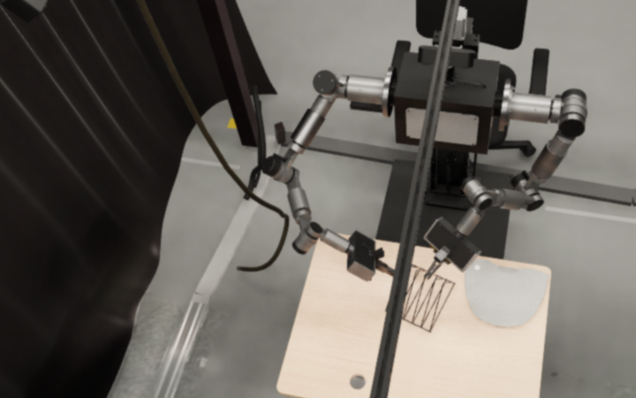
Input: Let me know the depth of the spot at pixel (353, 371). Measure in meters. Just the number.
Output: 2.45
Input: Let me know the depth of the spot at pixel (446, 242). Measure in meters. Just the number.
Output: 2.34
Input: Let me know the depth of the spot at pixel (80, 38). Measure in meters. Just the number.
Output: 3.00
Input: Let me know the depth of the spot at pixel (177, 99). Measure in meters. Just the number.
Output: 3.78
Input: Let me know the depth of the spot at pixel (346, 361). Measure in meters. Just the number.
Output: 2.47
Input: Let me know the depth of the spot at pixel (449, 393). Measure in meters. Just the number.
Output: 2.38
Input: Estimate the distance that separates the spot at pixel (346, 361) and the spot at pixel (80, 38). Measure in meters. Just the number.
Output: 1.61
